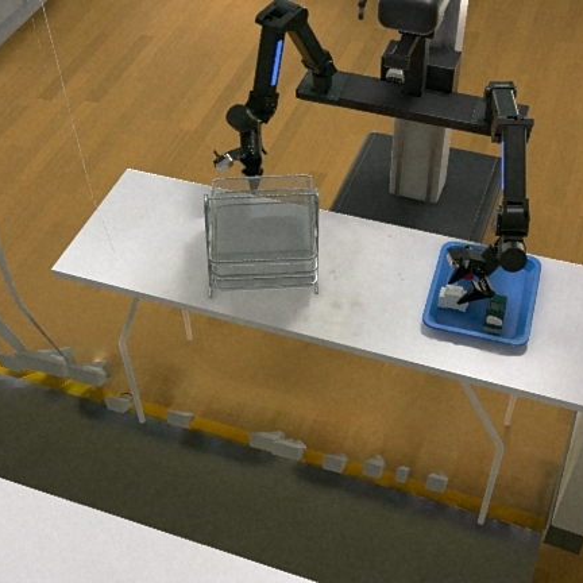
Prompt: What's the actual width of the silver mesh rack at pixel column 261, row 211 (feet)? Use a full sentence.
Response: The true width of the silver mesh rack at pixel column 261, row 211 is 0.9 feet.

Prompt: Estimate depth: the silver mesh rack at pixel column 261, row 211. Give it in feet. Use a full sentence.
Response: The z-distance from the camera to the silver mesh rack at pixel column 261, row 211 is 7.5 feet.

